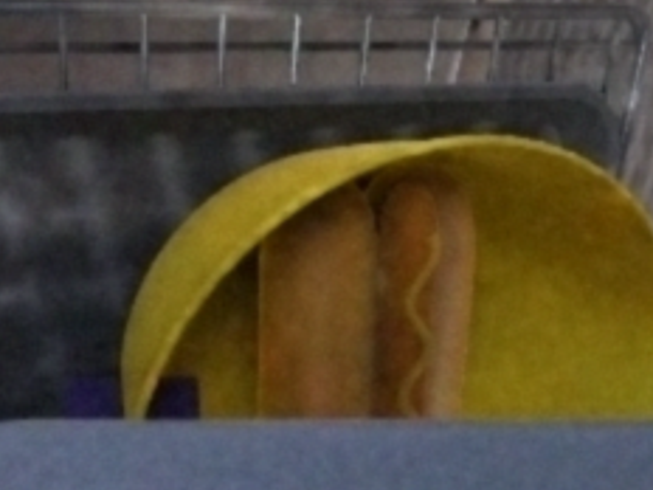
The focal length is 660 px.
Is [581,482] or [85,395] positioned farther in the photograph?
[85,395]

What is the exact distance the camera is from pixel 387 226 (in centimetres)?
13.9

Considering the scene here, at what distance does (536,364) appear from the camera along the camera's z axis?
18.9cm

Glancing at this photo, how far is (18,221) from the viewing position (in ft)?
0.471

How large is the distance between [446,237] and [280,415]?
0.050m

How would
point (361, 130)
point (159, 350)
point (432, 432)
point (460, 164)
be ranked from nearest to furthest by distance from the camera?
1. point (432, 432)
2. point (159, 350)
3. point (460, 164)
4. point (361, 130)

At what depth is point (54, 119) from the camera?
13.4 cm

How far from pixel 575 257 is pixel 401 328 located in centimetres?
4.8

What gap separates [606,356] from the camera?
17.6cm

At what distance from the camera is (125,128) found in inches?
5.76

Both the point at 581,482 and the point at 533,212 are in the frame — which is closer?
the point at 581,482

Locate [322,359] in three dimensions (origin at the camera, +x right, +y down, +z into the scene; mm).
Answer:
(-2, 23, 142)

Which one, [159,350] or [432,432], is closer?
[432,432]

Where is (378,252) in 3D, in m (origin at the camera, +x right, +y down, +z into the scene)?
(0.009, 0.001, 0.143)

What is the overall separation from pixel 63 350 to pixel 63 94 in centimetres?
6.7

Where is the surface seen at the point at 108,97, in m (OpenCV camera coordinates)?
(-0.047, -0.032, 0.137)

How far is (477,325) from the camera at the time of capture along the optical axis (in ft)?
0.651

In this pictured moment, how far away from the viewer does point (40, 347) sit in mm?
157

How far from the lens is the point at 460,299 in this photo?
0.153 m

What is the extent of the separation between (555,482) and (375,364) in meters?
0.101

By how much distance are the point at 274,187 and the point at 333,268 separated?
0.022 m

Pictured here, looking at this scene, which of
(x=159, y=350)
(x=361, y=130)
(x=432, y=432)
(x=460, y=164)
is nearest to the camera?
(x=432, y=432)

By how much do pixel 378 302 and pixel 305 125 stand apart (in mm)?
51
